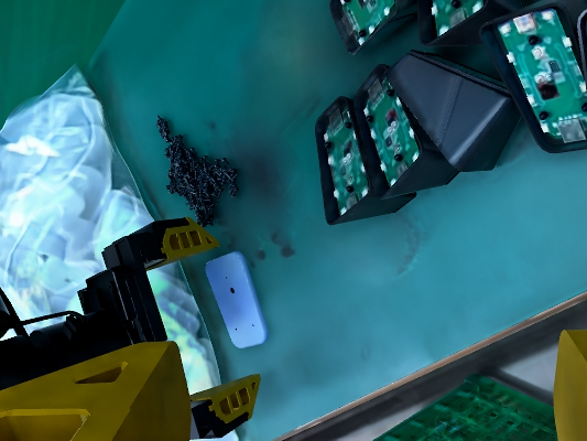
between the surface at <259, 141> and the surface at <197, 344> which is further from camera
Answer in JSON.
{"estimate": "surface at <197, 344>"}

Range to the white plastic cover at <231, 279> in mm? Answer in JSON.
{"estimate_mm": 595}

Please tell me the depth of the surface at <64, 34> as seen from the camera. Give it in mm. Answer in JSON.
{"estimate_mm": 720}

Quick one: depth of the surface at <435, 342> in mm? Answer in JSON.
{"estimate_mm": 468}

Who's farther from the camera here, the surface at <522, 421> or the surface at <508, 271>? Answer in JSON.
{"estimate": "surface at <522, 421>"}

